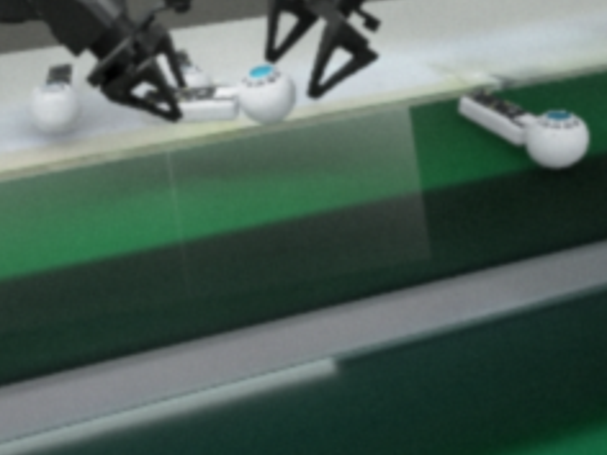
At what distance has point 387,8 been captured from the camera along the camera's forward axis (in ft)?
3.565

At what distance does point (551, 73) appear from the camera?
2.922 ft

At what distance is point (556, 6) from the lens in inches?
42.84

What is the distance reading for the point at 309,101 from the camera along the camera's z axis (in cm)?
82.8

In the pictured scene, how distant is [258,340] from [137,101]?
0.295 m

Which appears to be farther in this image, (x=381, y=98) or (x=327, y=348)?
(x=381, y=98)

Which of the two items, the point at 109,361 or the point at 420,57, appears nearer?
the point at 109,361

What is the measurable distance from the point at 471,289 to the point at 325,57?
0.264 meters

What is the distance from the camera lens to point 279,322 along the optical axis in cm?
54.1

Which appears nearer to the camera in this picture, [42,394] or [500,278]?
[42,394]

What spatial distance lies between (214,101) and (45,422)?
0.363 metres

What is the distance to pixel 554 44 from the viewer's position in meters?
0.964

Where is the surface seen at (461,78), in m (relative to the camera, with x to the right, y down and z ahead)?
(0.227, -0.216, 0.879)

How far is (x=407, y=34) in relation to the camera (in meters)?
0.999

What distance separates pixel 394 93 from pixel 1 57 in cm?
63.5

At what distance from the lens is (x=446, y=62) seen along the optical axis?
918 millimetres

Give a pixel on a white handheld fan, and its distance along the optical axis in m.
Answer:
(271, 96), 0.633 m

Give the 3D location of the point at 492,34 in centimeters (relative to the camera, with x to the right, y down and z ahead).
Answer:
(30.7, -31.7, 99.6)
